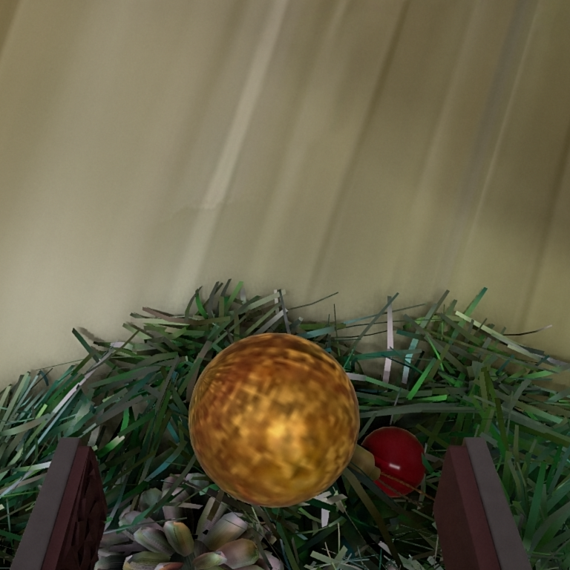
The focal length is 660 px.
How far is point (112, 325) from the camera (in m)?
0.209
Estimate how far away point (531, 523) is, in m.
0.148
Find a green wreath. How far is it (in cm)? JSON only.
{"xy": [142, 521], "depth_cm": 15.8}
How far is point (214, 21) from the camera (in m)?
0.216
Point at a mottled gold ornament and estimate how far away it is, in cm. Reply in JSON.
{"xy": [256, 389], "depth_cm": 13.5}
